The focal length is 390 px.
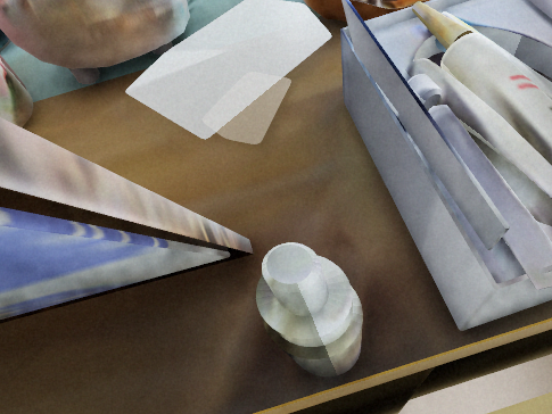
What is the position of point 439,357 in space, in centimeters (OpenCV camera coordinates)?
(8.7, 7.9, 19.4)

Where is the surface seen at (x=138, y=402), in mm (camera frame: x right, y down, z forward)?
(-70, 104, 210)

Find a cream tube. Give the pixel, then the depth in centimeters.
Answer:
[471,113], 18.7 centimeters

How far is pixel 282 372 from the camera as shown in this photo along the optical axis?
0.202 m

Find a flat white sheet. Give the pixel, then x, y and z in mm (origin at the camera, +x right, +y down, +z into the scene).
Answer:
(231, 73), at (-34, -110, 335)

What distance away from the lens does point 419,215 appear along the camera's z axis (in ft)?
0.670

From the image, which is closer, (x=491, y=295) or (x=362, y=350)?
(x=491, y=295)

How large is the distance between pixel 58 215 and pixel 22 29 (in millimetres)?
308

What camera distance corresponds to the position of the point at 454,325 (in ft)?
0.645

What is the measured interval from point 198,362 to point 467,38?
0.756 feet

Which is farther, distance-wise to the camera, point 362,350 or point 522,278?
point 362,350

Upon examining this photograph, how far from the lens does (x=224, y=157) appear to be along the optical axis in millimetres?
294

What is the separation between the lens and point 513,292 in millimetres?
155

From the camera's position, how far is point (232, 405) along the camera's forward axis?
19.9 centimetres

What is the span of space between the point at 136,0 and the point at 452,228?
0.292 m

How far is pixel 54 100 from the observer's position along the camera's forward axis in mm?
370

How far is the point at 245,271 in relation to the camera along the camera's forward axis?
0.784 ft

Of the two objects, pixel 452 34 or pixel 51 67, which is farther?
pixel 51 67

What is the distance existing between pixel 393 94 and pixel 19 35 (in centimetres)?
28.9
